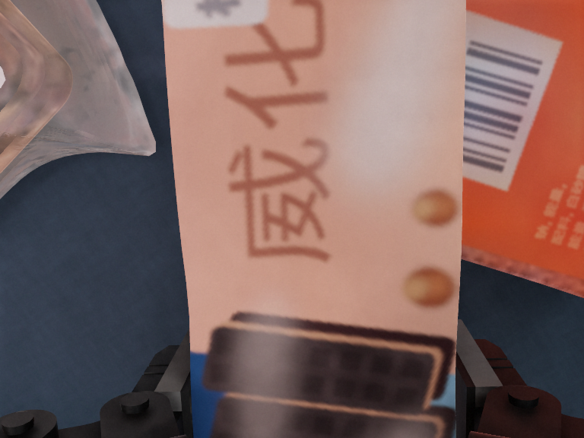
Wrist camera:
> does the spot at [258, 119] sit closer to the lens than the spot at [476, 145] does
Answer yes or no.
Yes
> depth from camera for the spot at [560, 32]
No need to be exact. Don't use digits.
Seventeen centimetres
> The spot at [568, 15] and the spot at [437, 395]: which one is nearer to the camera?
The spot at [437, 395]
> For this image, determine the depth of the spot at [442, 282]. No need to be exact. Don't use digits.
Eleven centimetres
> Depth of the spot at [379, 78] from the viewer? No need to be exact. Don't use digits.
Eleven centimetres
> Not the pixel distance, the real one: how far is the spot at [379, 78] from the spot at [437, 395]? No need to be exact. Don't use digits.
Six centimetres
